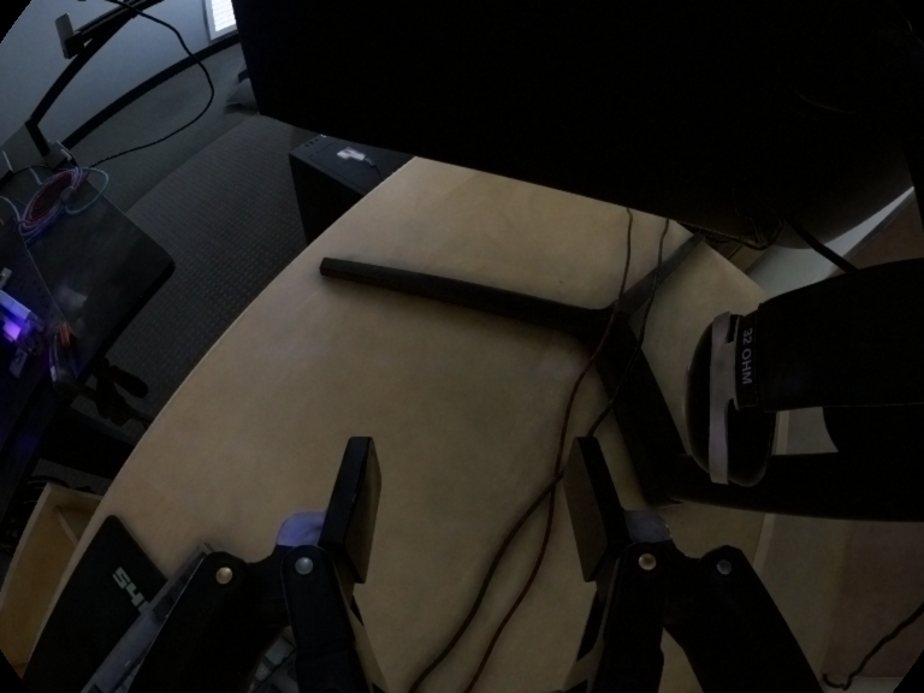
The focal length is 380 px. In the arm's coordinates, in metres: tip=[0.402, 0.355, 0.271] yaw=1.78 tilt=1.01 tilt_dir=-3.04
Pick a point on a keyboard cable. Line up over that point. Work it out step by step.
Keyboard cable: at (466, 622)
Spot straight below the gripper: (427, 493)
Gap right in the picture ≈ 0.028 m
Gap up in the picture ≈ -0.102 m
Picture right, in the arm's axes = (cos(yaw), sin(yaw)) = (cos(1.78), sin(1.78)) = (-0.208, 0.978)
Picture up, in the arm's axes = (-sin(yaw), cos(yaw)) = (-0.978, -0.208)
Move = gap right × picture right + gap up × picture up = 0.028 × (-0.208, 0.978) + (-0.102) × (-0.978, -0.208) = (0.094, 0.049) m
Goal = tip + move = (0.402, 0.355) + (0.094, 0.049) = (0.496, 0.404) m
Distance to move = √(0.094² + 0.049²) = 0.106 m
Already lined up (within 0.02 m)? 0.106 ≥ 0.02, so no
